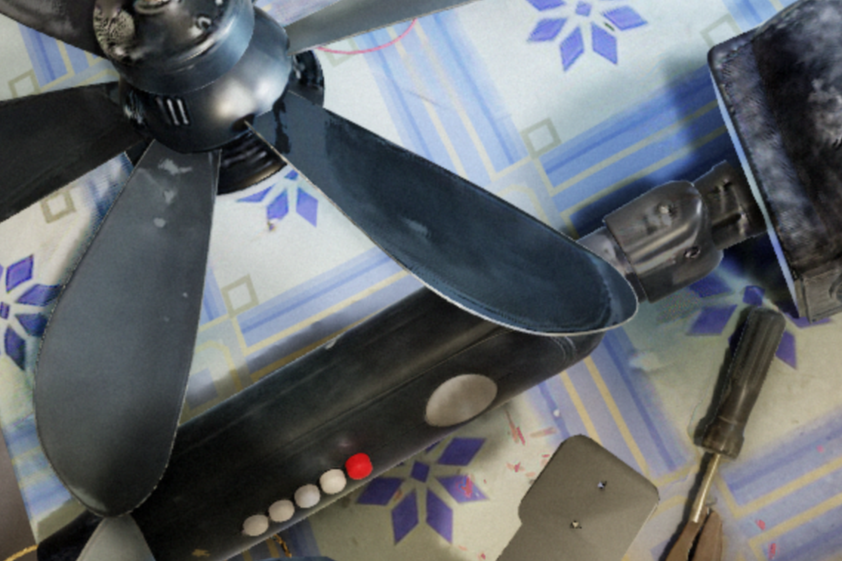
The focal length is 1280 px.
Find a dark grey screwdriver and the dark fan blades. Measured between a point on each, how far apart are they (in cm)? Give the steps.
Dark grey screwdriver: pixel (734, 421), depth ≈ 75.4 cm
Dark fan blades: pixel (237, 98), depth ≈ 81.8 cm
Offset in the image plane ≈ 35.9 cm
Depth offset = 81.8 − 75.4 = 6.4 cm
Straight-line distance = √(offset in the image plane² + depth offset²) = √(35.9² + 6.4²) = 36.5 cm
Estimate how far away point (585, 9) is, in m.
0.885
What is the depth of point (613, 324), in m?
0.707
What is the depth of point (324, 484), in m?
0.768
